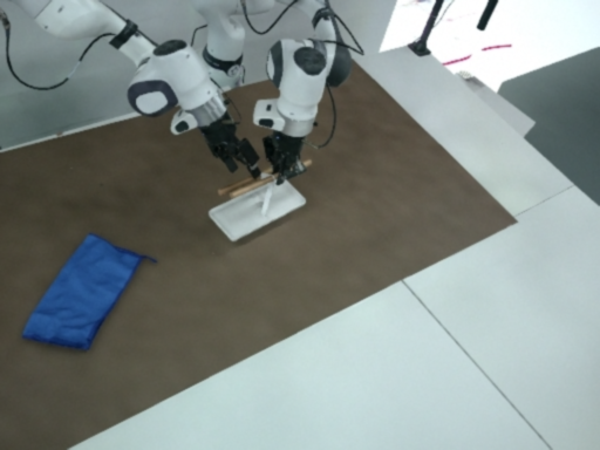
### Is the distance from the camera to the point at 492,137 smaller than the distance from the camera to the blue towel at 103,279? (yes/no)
No

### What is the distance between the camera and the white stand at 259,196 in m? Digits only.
1.69

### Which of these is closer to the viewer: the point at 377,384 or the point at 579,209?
point at 377,384

